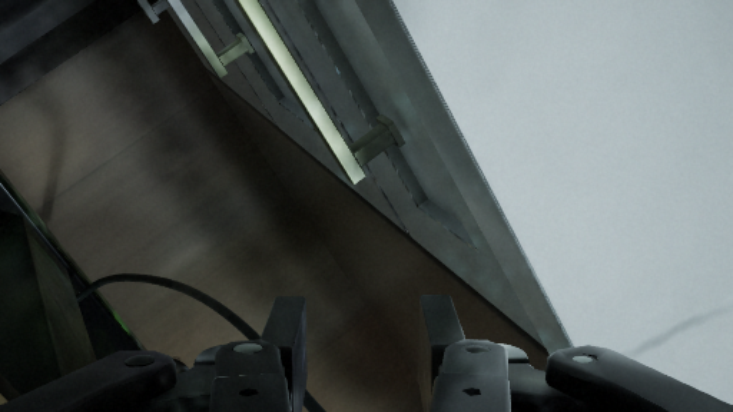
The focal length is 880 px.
the spot at pixel <612, 7> side relative to gripper (left/right): Right.
the spot at pixel <732, 52> side relative to gripper (left/right): Right.
the spot at pixel <308, 112> side relative to gripper (left/right): Left.
